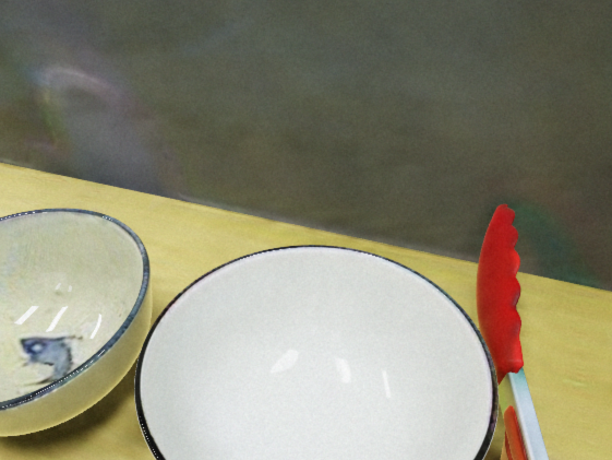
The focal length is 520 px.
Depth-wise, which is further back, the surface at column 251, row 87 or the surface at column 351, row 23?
The surface at column 251, row 87
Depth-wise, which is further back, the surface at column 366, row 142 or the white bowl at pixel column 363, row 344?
The surface at column 366, row 142
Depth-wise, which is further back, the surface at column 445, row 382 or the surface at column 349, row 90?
The surface at column 349, row 90
